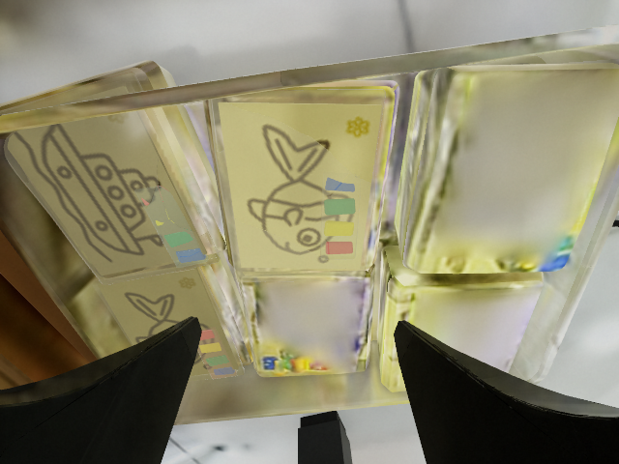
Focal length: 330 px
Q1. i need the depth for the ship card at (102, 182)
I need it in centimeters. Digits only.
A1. 19.9

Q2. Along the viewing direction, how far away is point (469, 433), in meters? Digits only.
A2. 0.086

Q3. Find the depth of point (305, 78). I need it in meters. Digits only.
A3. 0.151

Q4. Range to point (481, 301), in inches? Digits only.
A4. 9.2

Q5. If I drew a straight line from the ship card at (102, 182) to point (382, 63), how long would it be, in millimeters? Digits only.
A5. 173

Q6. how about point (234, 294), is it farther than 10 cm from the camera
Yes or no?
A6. Yes.

